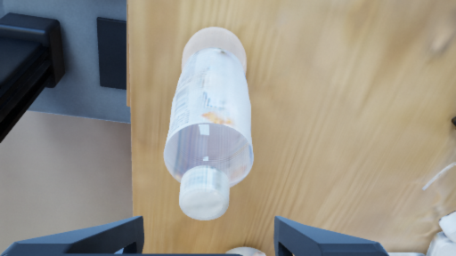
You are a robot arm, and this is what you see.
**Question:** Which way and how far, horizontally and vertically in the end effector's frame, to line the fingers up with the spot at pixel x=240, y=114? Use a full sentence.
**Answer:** It's 17 mm to the right and 39 mm up in the gripper's frame.

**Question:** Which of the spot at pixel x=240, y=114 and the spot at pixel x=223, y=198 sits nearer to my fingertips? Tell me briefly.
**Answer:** It would be the spot at pixel x=223, y=198.

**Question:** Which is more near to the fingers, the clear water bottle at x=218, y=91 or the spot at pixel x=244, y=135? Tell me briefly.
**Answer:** Nearer: the spot at pixel x=244, y=135

